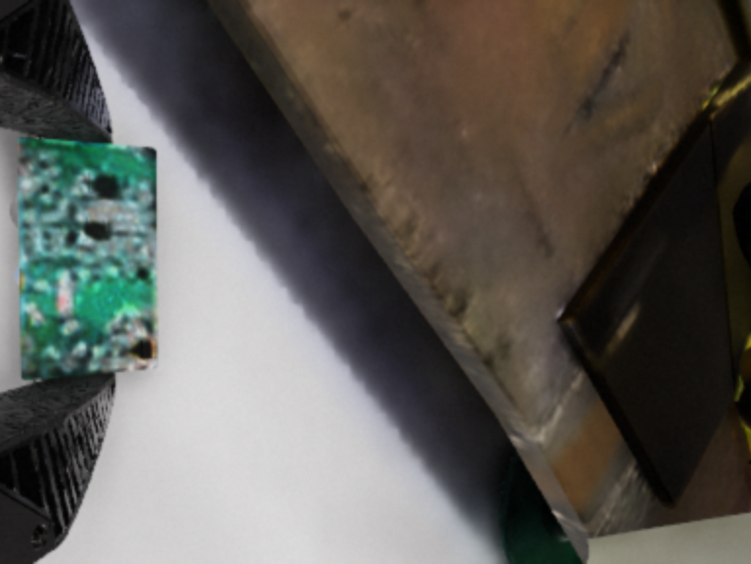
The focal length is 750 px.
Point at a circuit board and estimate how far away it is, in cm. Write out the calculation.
Pixel: (83, 235)
Endpoints: (82, 141), (85, 373)
Size in pixels = sqrt((85 - 82)^2 + (373 - 141)^2) = 232 px
Actual size ≈ 5.8 cm
Depth = focal length * actual size / size in pixels = 750 * 5.8 / 232 = 18.8 cm
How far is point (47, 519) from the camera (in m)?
0.149
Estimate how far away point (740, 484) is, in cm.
25.5
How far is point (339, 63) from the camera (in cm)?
14.9
